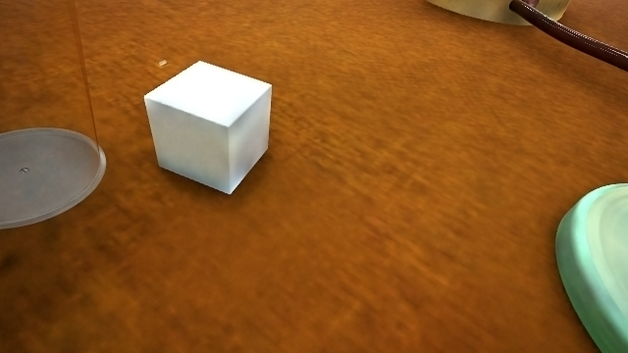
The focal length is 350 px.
From the viewpoint of this photo, the white block at x=209, y=150 is 91 mm away.
Between the dark brown lamp cord at x=609, y=57 and pixel x=532, y=12, the one closer to the camera is the dark brown lamp cord at x=609, y=57.
Depth-wise, pixel x=521, y=13 exceeds pixel x=243, y=146 by 109 mm.
The white block at x=209, y=150 and the dark brown lamp cord at x=609, y=57 sit about 190 mm from each other.
Looking at pixel x=578, y=48 and pixel x=171, y=93, what sits nearer the lens is pixel x=171, y=93.
